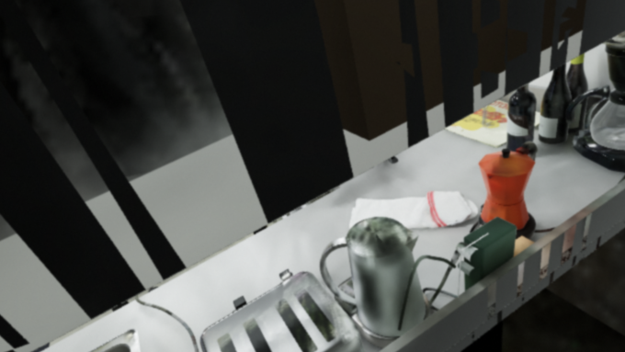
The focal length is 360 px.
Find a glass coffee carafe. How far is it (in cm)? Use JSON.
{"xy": [612, 134], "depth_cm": 100.2}
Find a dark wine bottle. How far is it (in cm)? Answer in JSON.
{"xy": [551, 103], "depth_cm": 113.1}
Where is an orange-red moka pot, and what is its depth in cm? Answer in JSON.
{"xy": [506, 187], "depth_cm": 82.5}
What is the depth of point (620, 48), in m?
0.901
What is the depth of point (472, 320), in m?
0.741
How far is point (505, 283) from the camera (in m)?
0.743
